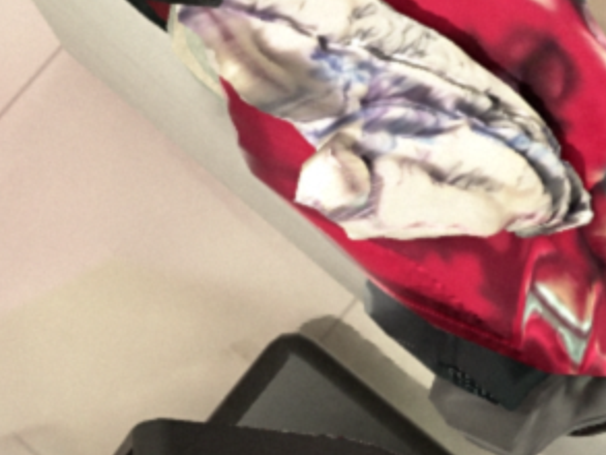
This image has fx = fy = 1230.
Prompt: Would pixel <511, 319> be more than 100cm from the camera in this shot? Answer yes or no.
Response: No.

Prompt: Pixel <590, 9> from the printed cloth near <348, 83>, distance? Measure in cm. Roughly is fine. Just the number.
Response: 12

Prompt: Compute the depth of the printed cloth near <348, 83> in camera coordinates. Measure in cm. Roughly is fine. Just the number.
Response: 50

